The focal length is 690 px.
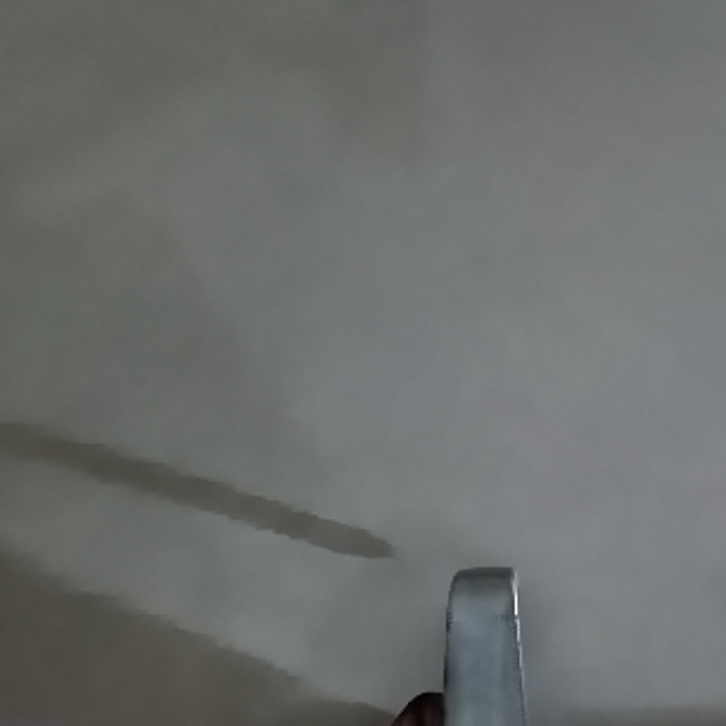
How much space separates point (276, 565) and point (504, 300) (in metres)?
0.170

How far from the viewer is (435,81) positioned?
18.77 inches

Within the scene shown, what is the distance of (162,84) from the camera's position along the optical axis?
1.842ft

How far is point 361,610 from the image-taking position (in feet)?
0.881

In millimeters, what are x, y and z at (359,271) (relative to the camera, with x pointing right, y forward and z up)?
(2, 391, 44)

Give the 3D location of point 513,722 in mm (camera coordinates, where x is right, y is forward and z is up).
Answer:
(41, 170, -99)

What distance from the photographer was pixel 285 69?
20.89 inches

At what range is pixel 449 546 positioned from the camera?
0.275 metres

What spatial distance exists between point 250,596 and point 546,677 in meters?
0.129

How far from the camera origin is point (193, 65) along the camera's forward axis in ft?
1.857

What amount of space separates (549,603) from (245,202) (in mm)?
307

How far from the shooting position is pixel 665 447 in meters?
0.274

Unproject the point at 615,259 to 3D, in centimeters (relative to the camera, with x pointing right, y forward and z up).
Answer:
(12.8, 34.6, 4.8)

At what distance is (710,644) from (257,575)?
0.609ft

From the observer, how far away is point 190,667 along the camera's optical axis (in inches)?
10.82

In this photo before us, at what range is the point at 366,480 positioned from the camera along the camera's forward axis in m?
0.307
